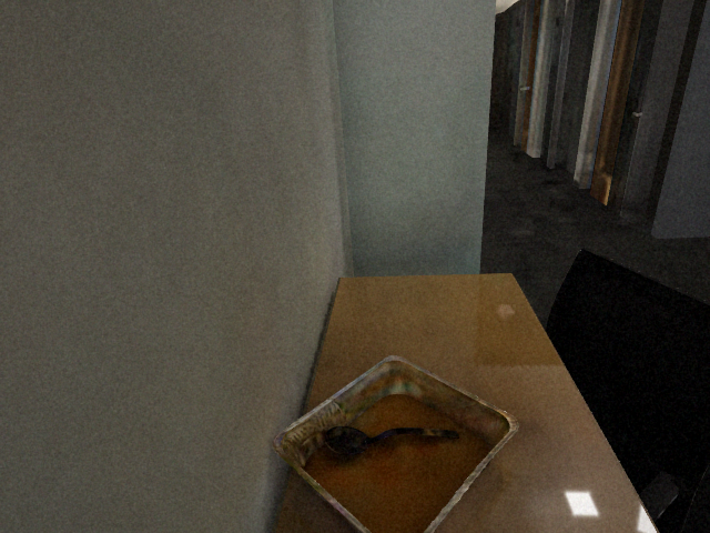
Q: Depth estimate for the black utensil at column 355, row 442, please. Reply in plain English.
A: Measured from the camera, the black utensil at column 355, row 442 is 745 mm away.
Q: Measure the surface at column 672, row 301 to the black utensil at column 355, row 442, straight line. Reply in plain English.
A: Going straight from the surface at column 672, row 301 to the black utensil at column 355, row 442 covers 721 mm.
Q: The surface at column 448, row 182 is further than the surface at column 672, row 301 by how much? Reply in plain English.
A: With the surface at column 672, row 301 set to zero depth, the surface at column 448, row 182 sits at 875 mm.
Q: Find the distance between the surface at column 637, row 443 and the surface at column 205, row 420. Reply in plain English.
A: The vector from the surface at column 637, row 443 to the surface at column 205, row 420 has a length of 979 mm.
